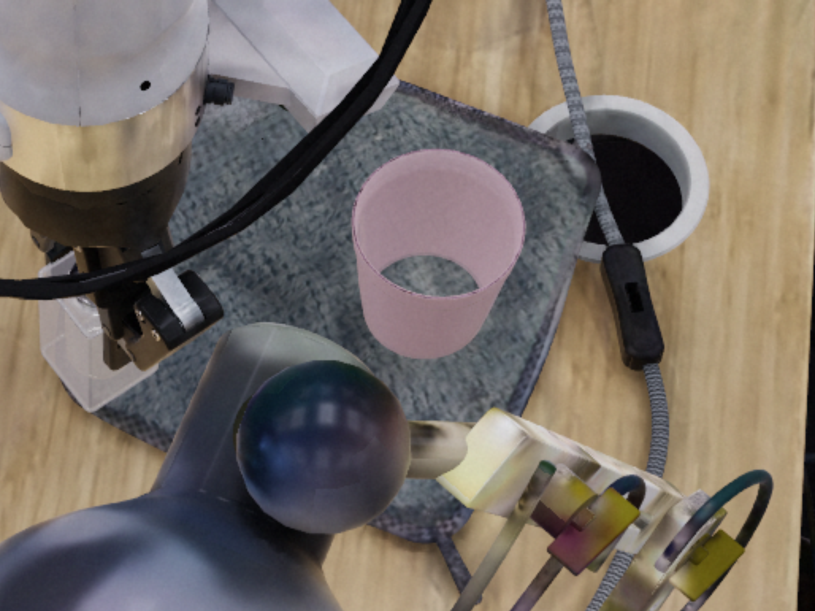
Would the pink cup located at <440, 200> go between two walls 0.45 ft apart?
a. Yes
b. No
=> a
